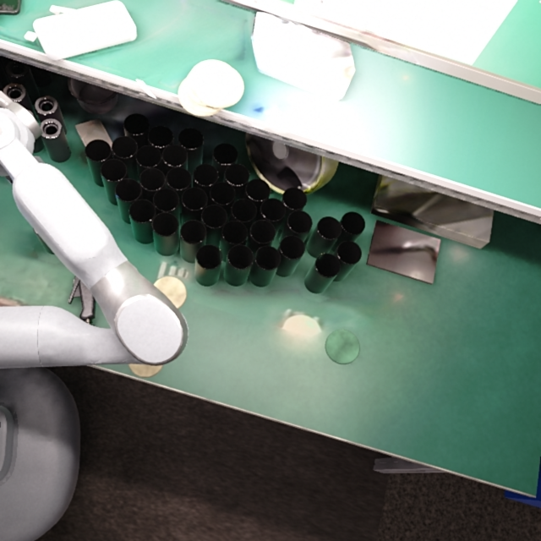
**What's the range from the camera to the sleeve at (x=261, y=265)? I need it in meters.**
1.33 m.

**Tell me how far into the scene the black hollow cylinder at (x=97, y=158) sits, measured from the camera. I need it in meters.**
1.31 m.

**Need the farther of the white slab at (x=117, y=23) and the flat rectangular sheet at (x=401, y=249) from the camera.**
The flat rectangular sheet.

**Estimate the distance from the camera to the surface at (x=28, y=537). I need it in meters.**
1.70 m.

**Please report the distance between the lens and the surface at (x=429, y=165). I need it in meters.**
1.01 m.

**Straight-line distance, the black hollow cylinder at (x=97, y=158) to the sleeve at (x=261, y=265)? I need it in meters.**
0.43 m.

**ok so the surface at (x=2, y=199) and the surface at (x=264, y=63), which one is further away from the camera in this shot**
The surface at (x=2, y=199).

